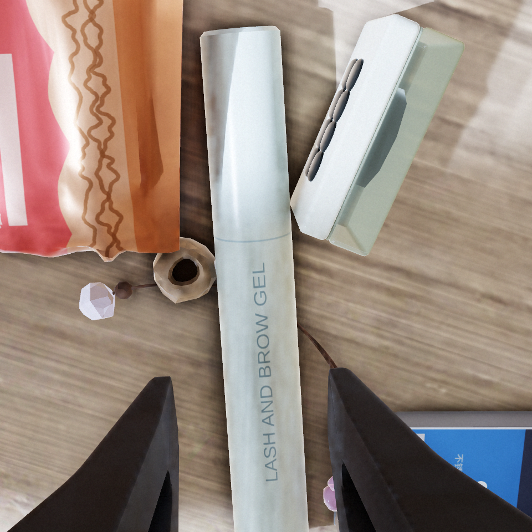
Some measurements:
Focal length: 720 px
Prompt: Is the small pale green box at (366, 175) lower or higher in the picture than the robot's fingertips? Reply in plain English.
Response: In the picture, the small pale green box at (366, 175) appears higher than the robot's fingertips.

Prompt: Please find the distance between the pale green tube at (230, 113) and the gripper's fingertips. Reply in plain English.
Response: Straight-line range from the fingertips to the pale green tube at (230, 113): 5.0 centimetres.

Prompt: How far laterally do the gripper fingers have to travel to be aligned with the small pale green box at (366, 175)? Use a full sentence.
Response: The lateral offset of the small pale green box at (366, 175) from the gripper fingertips is 1.9 centimetres right.

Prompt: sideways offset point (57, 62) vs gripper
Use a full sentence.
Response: Centering the tool tip on point (57, 62) calls for a sideways translation of 3.0 centimetres left.

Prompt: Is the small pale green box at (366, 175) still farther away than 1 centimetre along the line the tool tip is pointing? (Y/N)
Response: Y

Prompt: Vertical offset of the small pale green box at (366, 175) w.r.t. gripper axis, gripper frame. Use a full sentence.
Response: In the end effector frame, the vertical misalignment between the approach axis and the small pale green box at (366, 175) is 3.1 centimetres up.

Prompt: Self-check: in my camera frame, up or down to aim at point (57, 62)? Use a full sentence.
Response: In the camera picture, the jaws need to travel toward point (57, 62) by going up.

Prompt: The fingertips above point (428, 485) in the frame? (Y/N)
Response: Y.

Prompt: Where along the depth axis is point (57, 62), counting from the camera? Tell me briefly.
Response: Looking through the camera, point (57, 62) is about 11.2 centimetres away.

